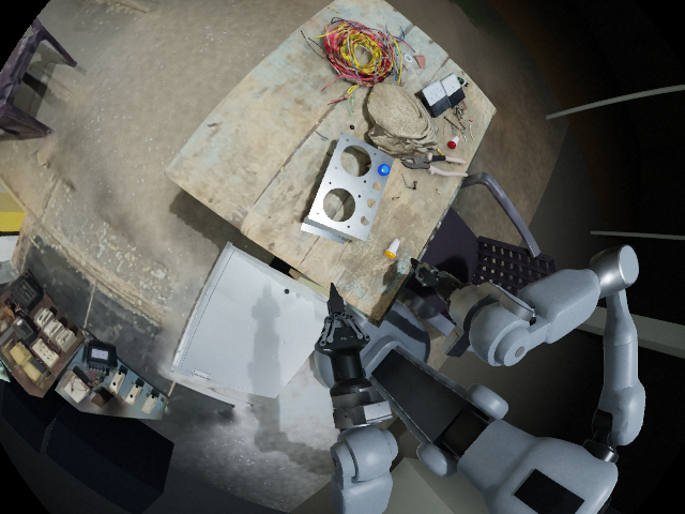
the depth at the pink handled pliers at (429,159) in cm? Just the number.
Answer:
66.1
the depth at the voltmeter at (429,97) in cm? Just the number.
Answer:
61.5
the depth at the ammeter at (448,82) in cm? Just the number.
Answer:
62.6
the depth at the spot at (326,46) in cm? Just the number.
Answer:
54.9
